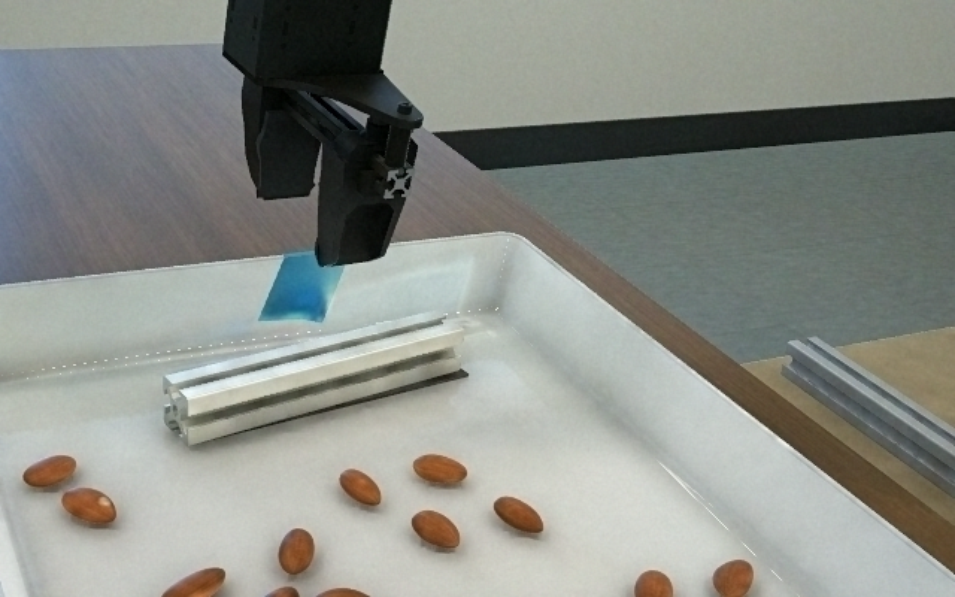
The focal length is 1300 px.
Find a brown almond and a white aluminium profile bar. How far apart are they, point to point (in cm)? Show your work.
Brown almond: pixel (427, 467), depth ~ 45.2 cm
White aluminium profile bar: pixel (209, 417), depth ~ 46.5 cm
Difference in the image plane ~ 8.0 cm
Depth difference = 46.5 - 45.2 = 1.3 cm
Distance = sqrt(difference in the image plane**2 + depth difference**2) = sqrt(8.0**2 + 1.3**2) = 8.1 cm
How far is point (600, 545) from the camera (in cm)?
43.0
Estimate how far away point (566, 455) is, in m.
0.48
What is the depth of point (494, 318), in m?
0.58
